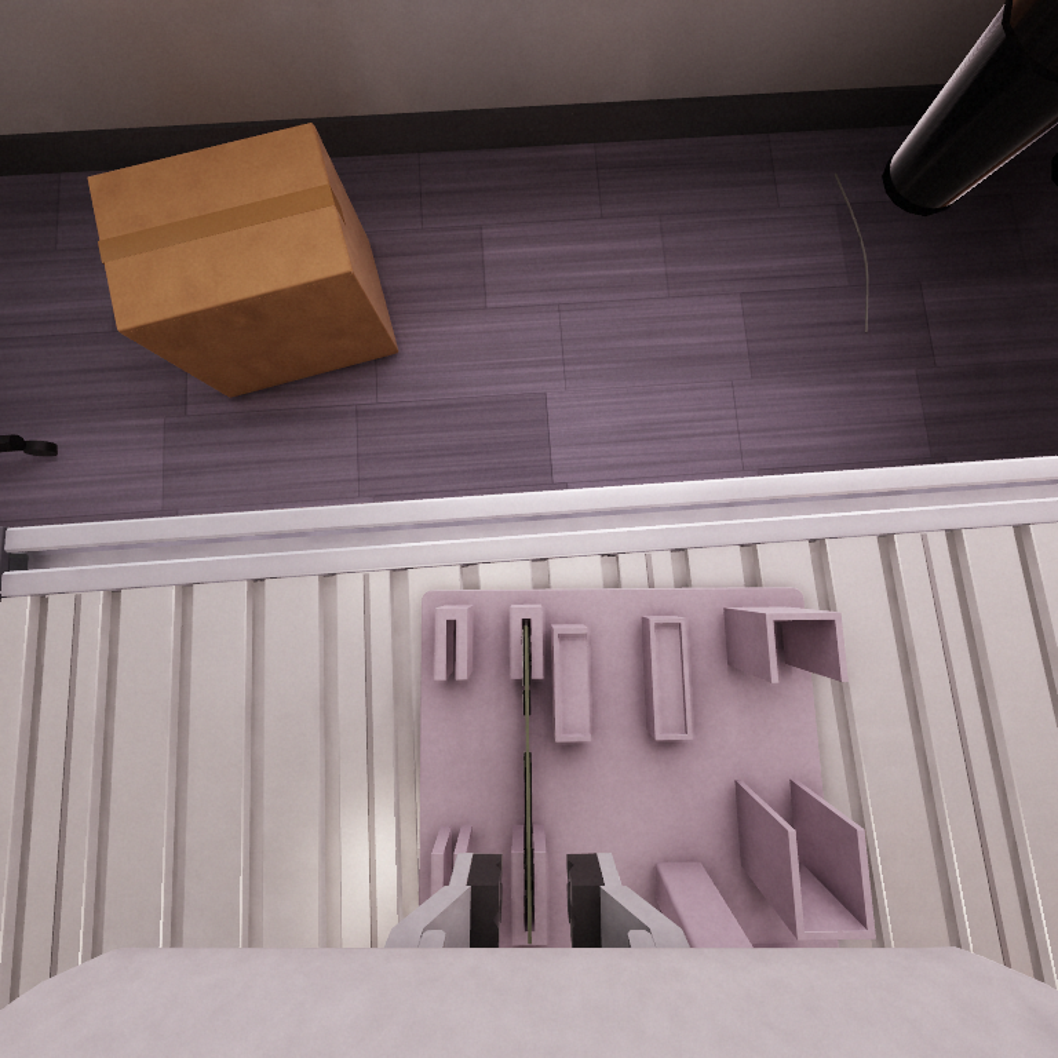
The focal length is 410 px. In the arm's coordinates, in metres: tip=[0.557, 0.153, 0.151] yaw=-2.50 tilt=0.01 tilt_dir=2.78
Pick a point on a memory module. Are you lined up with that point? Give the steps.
Memory module: at (526, 763)
Spot straight below the gripper: (531, 765)
Error right in the picture: about -0.003 m
Error up in the picture: about 0.014 m
Picture right, in the arm's axes = (cos(yaw), sin(yaw)) = (cos(-2.50), sin(-2.50)) = (-0.801, -0.598)
Picture up, in the arm's axes = (-sin(yaw), cos(yaw)) = (0.598, -0.801)
Move = error right * picture right + error up * picture up = -0.003 * (-0.801, -0.598) + 0.014 * (0.598, -0.801) = (0.011, -0.009) m
Goal = tip + move = (0.557, 0.153) + (0.011, -0.009) = (0.568, 0.144) m
Length of the move = sqrt(0.011^2 + (-0.009)^2) = 0.014 m
Lined up (within 0.02 m)? 0.014 < 0.02, so yes
